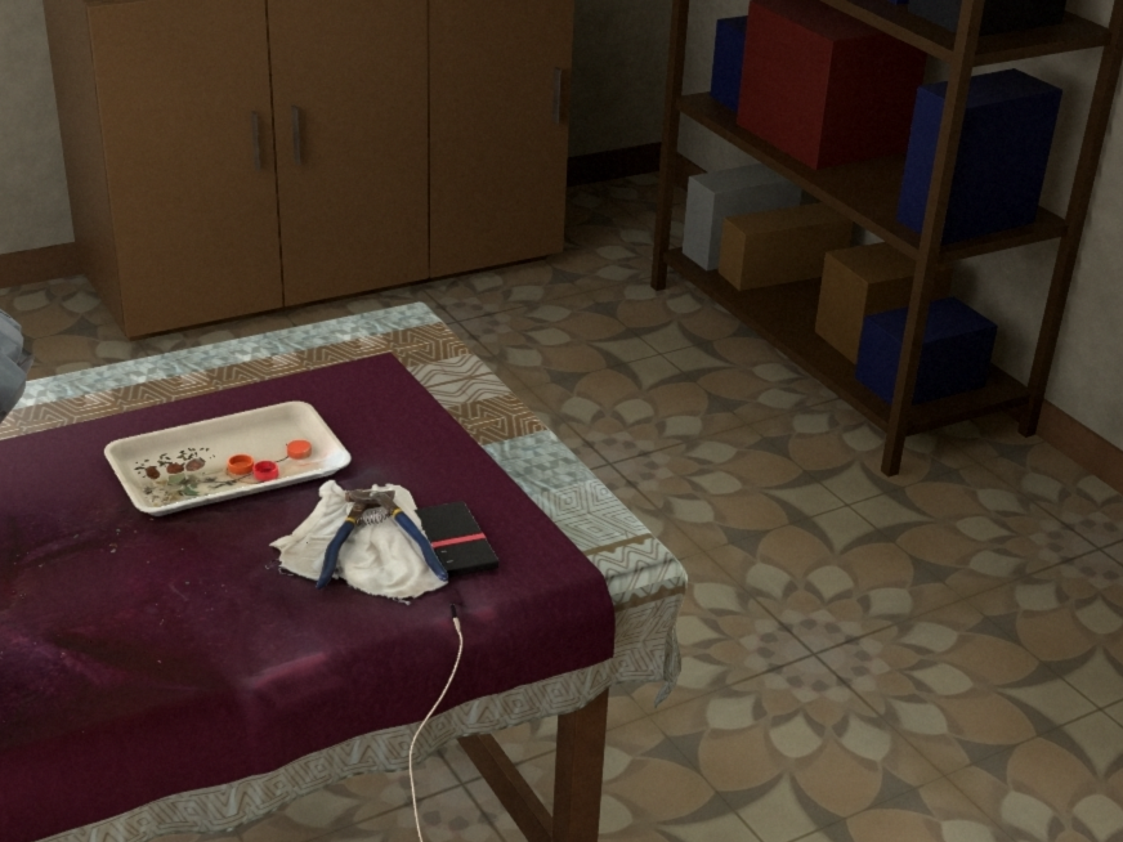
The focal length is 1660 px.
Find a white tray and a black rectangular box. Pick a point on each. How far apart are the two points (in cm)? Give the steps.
White tray: pixel (273, 430), depth ≈ 227.1 cm
Black rectangular box: pixel (448, 525), depth ≈ 208.0 cm
Difference across the image ≈ 28.2 cm
Depth difference = 227.1 - 208.0 = 19.1 cm
Total distance = sqrt(difference across the image^2 + depth difference^2) = sqrt(28.2^2 + 19.1^2) = 34.1 cm
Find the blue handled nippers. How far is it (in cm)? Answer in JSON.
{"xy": [407, 524], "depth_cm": 204.8}
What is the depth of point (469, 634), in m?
1.951
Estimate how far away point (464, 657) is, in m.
1.949
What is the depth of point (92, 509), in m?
2.106
